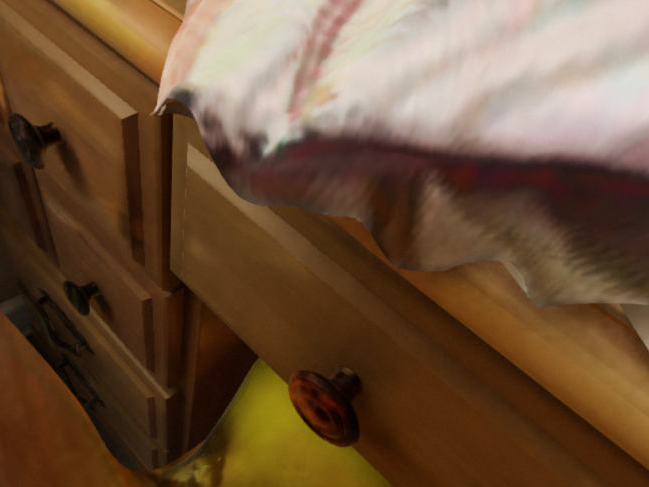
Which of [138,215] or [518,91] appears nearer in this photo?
[518,91]

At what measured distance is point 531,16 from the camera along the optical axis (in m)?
0.065

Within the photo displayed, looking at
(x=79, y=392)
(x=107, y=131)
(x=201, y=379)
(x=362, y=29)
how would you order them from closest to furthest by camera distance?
(x=362, y=29) < (x=107, y=131) < (x=201, y=379) < (x=79, y=392)

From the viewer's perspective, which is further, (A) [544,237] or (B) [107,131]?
(B) [107,131]

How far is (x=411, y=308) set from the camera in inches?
5.67

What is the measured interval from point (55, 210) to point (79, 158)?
0.114m

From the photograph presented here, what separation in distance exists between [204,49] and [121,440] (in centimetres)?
69.0

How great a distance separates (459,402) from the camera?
14.2cm

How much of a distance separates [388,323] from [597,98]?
0.321ft

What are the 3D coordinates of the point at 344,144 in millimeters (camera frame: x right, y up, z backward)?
(4, 19, -86)

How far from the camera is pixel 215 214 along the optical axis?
182 millimetres

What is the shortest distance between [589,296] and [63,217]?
35.6 cm

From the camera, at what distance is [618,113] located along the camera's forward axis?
66mm

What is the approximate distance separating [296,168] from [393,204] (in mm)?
23

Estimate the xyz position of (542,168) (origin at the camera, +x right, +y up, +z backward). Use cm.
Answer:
(3.7, 1.3, -7.6)

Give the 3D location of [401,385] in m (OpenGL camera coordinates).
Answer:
(0.026, -0.049, -0.157)

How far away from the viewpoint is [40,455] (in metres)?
0.110

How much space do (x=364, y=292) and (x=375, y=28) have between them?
9.1 centimetres

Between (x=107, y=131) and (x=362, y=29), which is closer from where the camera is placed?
(x=362, y=29)

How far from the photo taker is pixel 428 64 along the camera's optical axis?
0.073 meters

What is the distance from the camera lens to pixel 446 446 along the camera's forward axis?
157 millimetres

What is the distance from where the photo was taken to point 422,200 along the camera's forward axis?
89 mm

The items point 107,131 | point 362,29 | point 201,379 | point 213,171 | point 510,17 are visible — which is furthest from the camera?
point 201,379
